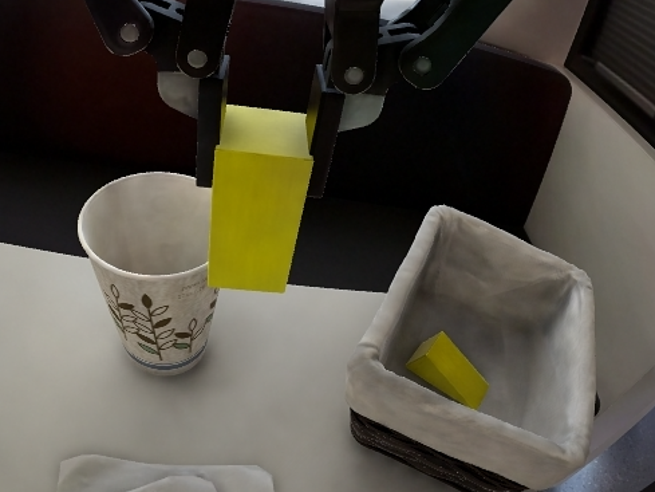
Measured in 3D, the distance from the yellow block at (x=268, y=149) to the white napkin at (x=103, y=476) is 22.2 centimetres.
Taking depth into account, the spot at (x=64, y=420) and the paper cup at (x=141, y=263) are 11.8 centimetres apart.
From the viewpoint of this photo, the paper cup at (x=141, y=263) is 30.1 centimetres away.
The camera sees the yellow block at (x=268, y=149) at a depth of 13.4 centimetres.
The nearer to the camera, of the spot at (x=323, y=402) and the white napkin at (x=103, y=476), is the white napkin at (x=103, y=476).
The spot at (x=58, y=130) has a depth from the camera of 79.4 centimetres.
The distance of the spot at (x=379, y=2) from the spot at (x=407, y=114) is about 75.8 centimetres.
As for the spot at (x=402, y=343) and the spot at (x=379, y=2), the farther away is the spot at (x=402, y=343).
